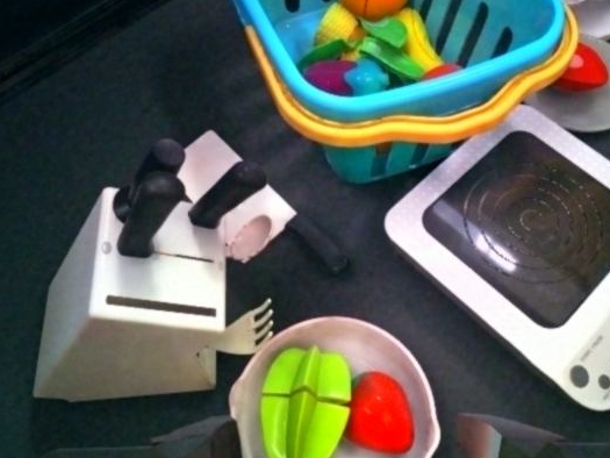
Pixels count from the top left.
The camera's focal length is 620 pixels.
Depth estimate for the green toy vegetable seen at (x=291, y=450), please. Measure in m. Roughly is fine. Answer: 0.34
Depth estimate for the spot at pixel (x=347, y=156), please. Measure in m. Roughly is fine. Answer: 0.41
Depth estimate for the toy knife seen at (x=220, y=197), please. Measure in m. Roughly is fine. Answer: 0.30
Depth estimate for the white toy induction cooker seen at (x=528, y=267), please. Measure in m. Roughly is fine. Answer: 0.39
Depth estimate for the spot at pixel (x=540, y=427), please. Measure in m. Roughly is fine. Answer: 0.37
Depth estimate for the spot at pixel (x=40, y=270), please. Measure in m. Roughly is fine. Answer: 0.45
